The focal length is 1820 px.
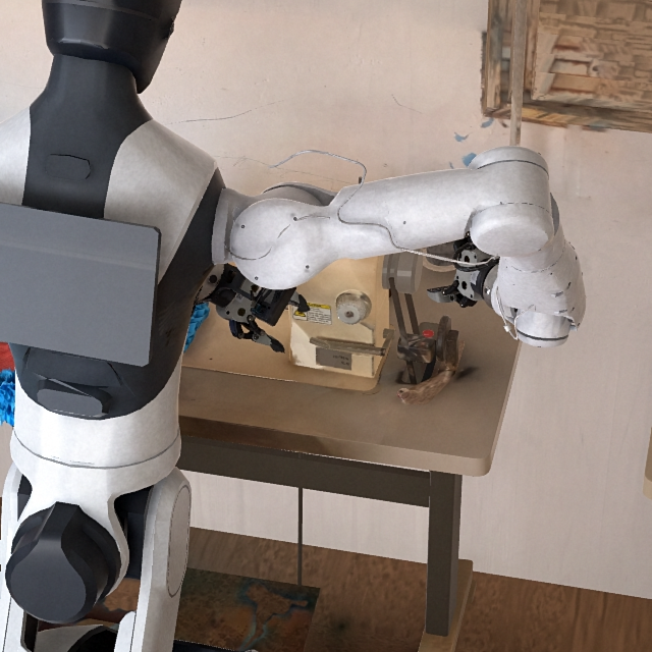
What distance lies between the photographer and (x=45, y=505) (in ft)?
7.858

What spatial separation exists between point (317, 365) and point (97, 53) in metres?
0.792

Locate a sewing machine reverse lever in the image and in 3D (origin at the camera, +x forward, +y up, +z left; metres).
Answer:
(343, 346), at (2.733, -0.031, -0.027)

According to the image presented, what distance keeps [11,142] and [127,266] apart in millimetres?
226

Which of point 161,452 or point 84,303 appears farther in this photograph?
point 161,452

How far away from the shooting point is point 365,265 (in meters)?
2.666

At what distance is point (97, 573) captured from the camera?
2356mm

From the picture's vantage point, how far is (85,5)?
2.153 metres

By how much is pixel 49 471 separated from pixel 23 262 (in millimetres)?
344

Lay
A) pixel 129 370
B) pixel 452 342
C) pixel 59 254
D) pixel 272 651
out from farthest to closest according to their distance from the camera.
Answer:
pixel 272 651, pixel 452 342, pixel 129 370, pixel 59 254

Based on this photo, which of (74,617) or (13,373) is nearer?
(74,617)

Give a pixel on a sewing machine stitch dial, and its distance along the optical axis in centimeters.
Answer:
[345,306], 268.2 centimeters

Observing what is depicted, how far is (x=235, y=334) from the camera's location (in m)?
2.642

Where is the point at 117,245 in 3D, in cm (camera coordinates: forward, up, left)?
(213.7, 9.5, 24.5)

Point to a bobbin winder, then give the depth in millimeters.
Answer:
[451,359], 2776 millimeters

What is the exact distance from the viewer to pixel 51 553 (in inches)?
91.78

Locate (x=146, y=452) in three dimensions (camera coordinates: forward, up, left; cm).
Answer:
(240.3, -16.8, 23.8)

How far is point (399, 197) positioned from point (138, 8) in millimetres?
384

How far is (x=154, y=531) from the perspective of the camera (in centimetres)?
245.5

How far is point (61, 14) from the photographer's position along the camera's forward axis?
84.53 inches
